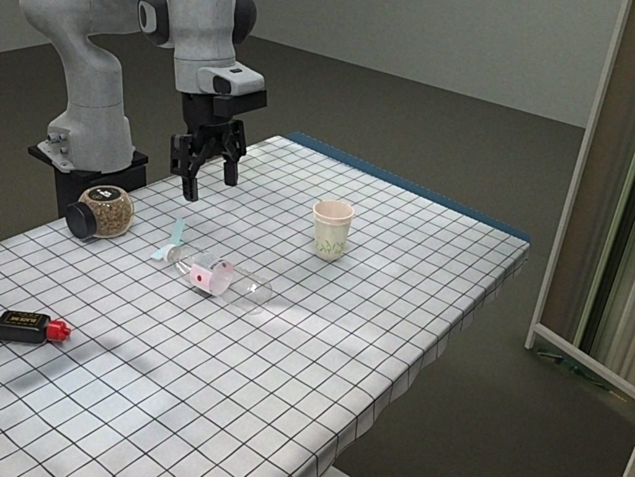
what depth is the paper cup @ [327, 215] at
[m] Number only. 1.34
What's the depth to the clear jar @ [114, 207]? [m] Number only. 1.29
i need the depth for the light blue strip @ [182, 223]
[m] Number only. 1.31
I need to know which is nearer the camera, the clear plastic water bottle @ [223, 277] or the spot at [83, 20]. clear plastic water bottle @ [223, 277]
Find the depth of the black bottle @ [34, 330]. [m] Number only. 1.03
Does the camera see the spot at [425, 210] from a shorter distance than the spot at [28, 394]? No.
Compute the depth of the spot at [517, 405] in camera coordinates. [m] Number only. 2.10
